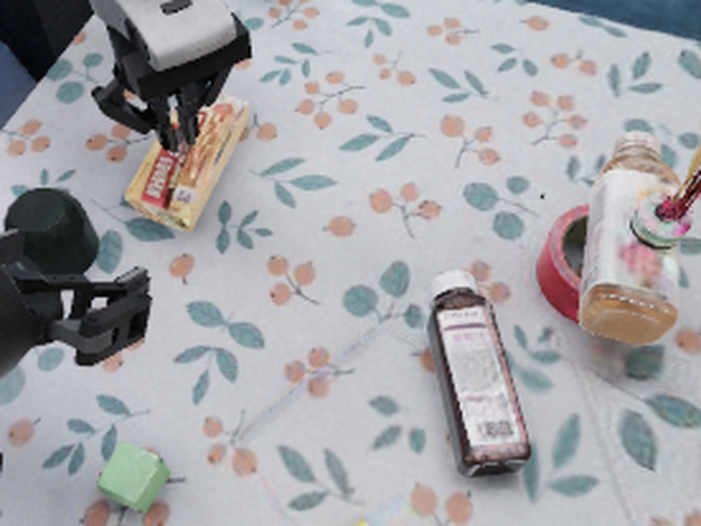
Distance between the dark brown bottle seen at (466, 384) and the green cube seen at (138, 476) please About 255 mm
Verify: width of the green cube seen at (138, 476) > 26 mm? (yes/no) Yes
How wide must the gripper open to fit around the dark brown bottle seen at (466, 384)? About 55 mm
What is the longest measurement of the dark brown bottle seen at (466, 384)? About 148 mm
